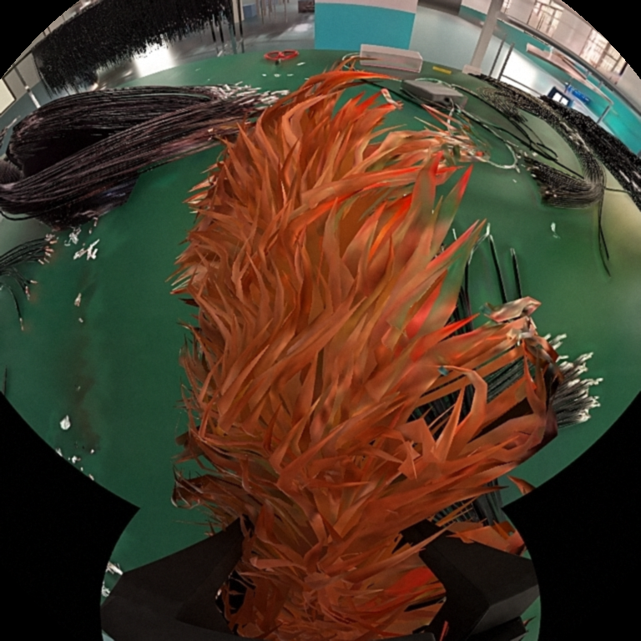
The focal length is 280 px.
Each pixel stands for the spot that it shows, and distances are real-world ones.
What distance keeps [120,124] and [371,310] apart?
0.490m

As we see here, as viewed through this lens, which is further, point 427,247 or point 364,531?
point 427,247

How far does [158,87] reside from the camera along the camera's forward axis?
0.304 meters

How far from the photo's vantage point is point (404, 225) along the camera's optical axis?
0.268 feet

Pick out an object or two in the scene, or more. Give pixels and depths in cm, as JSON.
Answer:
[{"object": "brown feather duster", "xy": [305, 280], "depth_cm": 8.6}, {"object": "black cables", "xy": [528, 104], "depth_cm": 43.2}, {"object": "white box", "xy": [402, 61], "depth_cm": 41.9}]

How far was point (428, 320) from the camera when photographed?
7.9 cm

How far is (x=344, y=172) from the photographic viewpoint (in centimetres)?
11.9

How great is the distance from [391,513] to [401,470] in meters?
0.013

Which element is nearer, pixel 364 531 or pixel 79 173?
pixel 364 531

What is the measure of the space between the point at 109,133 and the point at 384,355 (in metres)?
0.498

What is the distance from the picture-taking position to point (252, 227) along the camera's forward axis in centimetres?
11.2

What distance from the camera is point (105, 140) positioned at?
21.0cm

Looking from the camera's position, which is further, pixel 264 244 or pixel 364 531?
pixel 264 244

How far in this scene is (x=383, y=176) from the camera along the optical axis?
0.075m

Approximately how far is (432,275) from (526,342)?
0.301 ft

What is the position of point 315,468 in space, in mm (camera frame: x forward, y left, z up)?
(73, 2, -43)

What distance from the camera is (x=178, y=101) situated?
31.2 cm

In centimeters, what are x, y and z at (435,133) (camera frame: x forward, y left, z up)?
(12.7, -6.8, 11.0)
